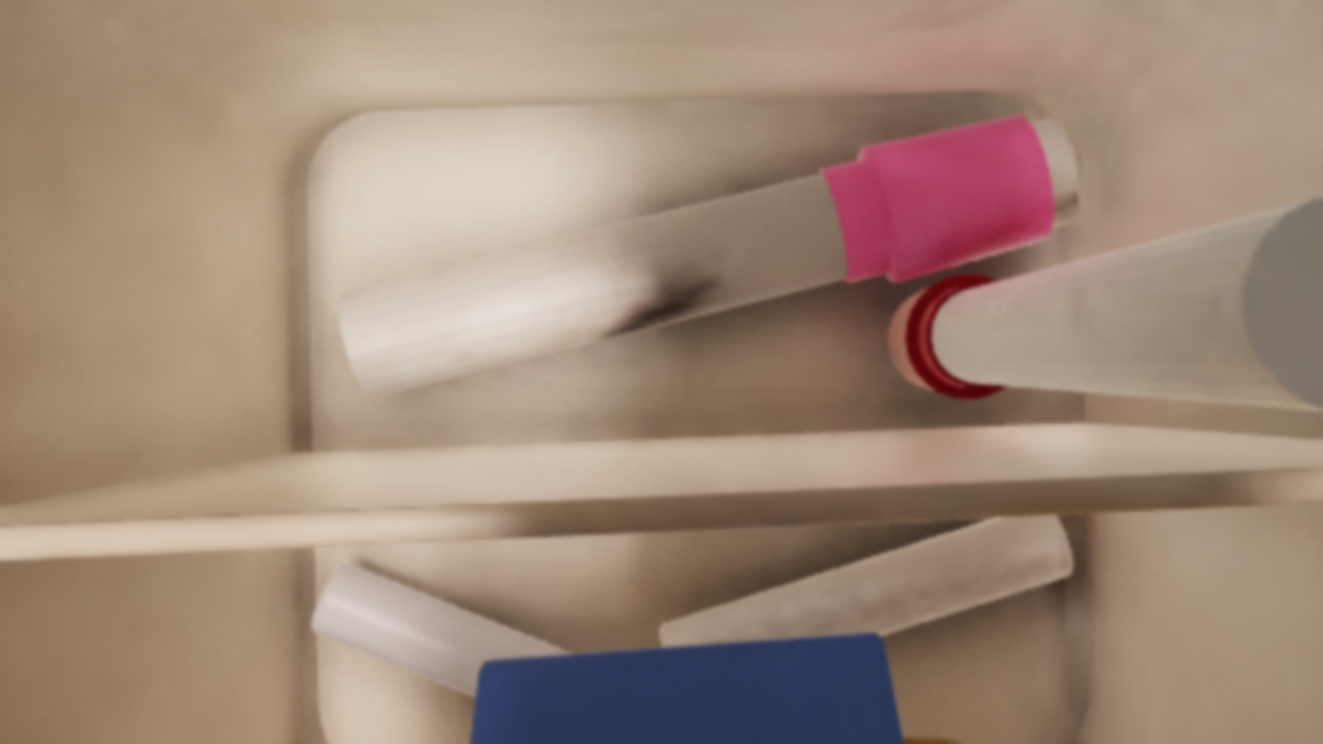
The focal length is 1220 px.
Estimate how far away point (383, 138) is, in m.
0.172
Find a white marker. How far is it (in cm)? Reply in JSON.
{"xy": [1156, 316], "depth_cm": 7.7}
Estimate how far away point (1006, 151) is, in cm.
15.4
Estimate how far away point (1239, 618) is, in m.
0.130
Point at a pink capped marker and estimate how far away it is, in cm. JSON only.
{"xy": [618, 269], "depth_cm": 15.6}
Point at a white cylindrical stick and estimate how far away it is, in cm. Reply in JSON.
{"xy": [417, 647], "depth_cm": 16.2}
